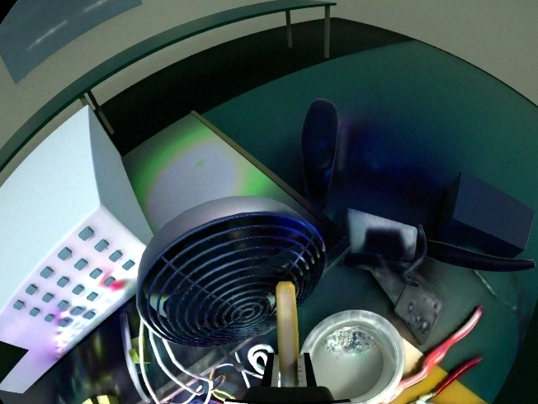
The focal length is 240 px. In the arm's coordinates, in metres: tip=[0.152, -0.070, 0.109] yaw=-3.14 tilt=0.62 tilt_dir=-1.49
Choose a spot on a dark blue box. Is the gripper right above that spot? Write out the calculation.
Dark blue box: pixel (488, 226)
Going straight down, the gripper lands at: (296, 356)
Error right in the image ≈ 0.284 m
Error up in the image ≈ 0.132 m
Image right, in the arm's axes = (cos(yaw), sin(yaw)) = (cos(-3.14), sin(-3.14)) = (-1.000, -0.002)
Image up, in the arm's axes = (-sin(yaw), cos(yaw)) = (0.002, -1.000)
Move = error right × image right + error up × image up = 0.284 × (-1.000, -0.002) + 0.132 × (0.002, -1.000) = (-0.284, -0.133) m
Target = tip + move = (0.152, -0.070) + (-0.284, -0.133) = (-0.132, -0.203) m
Distance to move = √((-0.284)² + (-0.133)²) = 0.314 m
Lined up (within 0.02 m)? 0.314 ≥ 0.02, so no
